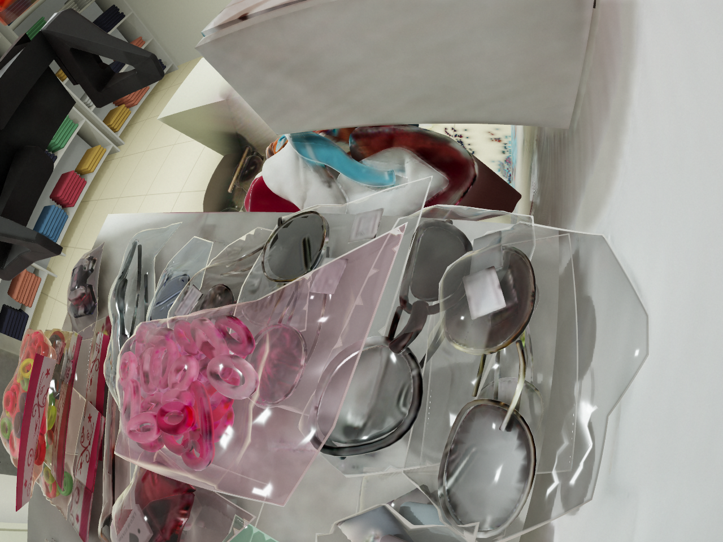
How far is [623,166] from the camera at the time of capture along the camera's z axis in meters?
0.118

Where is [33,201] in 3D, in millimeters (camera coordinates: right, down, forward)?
(-180, -38, 135)

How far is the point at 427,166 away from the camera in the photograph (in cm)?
29.4

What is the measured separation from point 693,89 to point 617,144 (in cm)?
7.4

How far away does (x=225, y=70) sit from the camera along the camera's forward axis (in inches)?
8.44

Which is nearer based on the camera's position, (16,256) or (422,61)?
(16,256)

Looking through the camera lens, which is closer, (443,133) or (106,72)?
(106,72)

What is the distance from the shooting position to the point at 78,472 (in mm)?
201

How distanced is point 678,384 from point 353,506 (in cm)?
15.9

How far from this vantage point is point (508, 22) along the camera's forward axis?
14.2cm

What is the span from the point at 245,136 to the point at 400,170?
1439mm

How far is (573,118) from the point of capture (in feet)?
0.683

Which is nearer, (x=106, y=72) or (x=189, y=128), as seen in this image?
(x=106, y=72)

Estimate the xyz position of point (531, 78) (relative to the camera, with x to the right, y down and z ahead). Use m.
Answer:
(0.100, -0.114, 0.172)

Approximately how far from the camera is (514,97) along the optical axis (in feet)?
0.628

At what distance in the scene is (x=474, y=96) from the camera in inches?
7.91

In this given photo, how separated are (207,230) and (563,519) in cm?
30.8
